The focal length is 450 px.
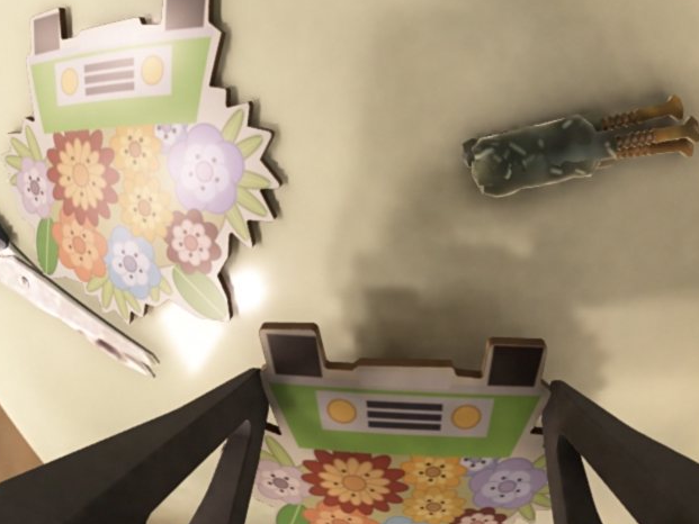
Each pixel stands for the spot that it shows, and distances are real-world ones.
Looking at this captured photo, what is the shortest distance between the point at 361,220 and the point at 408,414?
5.6 centimetres

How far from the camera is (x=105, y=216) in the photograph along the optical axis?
0.449ft

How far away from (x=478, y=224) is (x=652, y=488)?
87mm

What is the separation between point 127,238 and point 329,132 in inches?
2.98

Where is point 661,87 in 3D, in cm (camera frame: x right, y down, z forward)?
(8.5, -5.3, 9.8)

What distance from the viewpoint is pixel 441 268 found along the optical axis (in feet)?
0.43

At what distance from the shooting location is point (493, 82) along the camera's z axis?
0.355ft

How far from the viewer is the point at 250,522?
204 mm

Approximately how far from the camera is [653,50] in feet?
0.31

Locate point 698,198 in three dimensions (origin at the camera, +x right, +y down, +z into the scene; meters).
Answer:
(0.106, -0.023, 0.108)

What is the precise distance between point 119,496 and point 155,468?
0.034 ft

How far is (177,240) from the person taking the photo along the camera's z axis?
13.7 centimetres

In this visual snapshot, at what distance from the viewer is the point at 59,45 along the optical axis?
0.11 m

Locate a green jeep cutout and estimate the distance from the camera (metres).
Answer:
[342, 461], 0.124 metres

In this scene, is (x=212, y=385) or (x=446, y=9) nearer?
(x=446, y=9)

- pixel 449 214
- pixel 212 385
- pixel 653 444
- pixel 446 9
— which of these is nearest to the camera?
pixel 653 444

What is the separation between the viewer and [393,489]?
12.7 cm

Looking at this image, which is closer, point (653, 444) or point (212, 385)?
point (653, 444)
